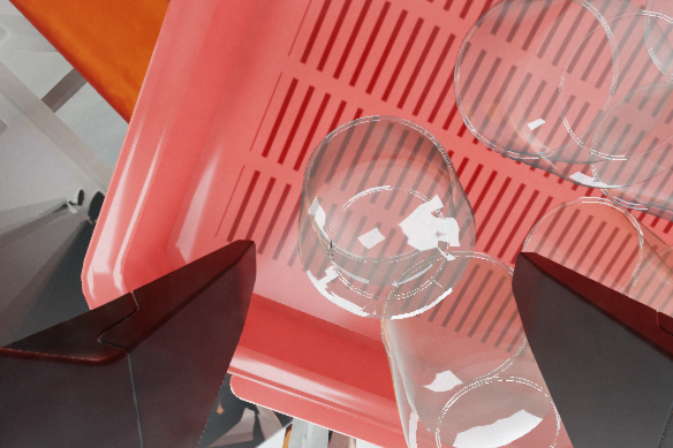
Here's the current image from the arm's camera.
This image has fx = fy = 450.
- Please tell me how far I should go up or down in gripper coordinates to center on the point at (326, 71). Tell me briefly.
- It's 42 mm up.
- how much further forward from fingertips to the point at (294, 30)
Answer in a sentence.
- Looking down the gripper's axis, the fingertips are behind the point at (294, 30) by 54 mm.
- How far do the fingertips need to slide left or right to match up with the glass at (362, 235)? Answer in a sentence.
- The side offset from the fingertips to the glass at (362, 235) works out to 6 mm to the left.
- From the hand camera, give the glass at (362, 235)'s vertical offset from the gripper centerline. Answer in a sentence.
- The vertical component of the glass at (362, 235)'s offset from the gripper axis, in the wrist image, is 6 mm up.
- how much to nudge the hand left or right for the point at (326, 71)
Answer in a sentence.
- The sideways correction needed to align the end effector with the point at (326, 71) is 17 mm to the left.
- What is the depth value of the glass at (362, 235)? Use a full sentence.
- The distance between the camera and the glass at (362, 235) comes out to 114 mm.
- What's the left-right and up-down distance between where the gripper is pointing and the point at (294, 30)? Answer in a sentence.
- Relative to where the gripper currently aims, the point at (294, 30) lies 27 mm to the left and 55 mm up.
